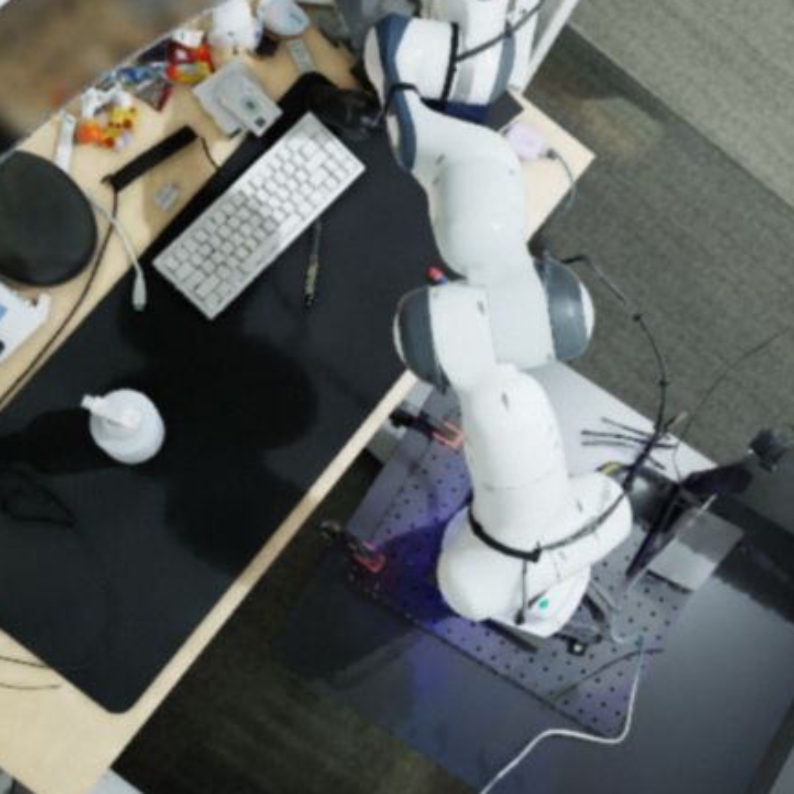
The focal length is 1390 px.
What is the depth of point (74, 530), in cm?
192.9
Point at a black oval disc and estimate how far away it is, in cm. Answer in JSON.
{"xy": [22, 220], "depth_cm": 192.9}
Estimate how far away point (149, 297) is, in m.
2.001
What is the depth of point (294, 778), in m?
2.652
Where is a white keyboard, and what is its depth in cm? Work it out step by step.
Location: (233, 235)
Endpoints: (181, 291), (337, 139)
Apparent size = √((337 - 181)² + (291 - 139)²) = 218 px
Physical size ≈ 31.9 cm
Distance = focal length × physical size / apparent size = 1390 × 31.9 / 218 = 203.4 cm
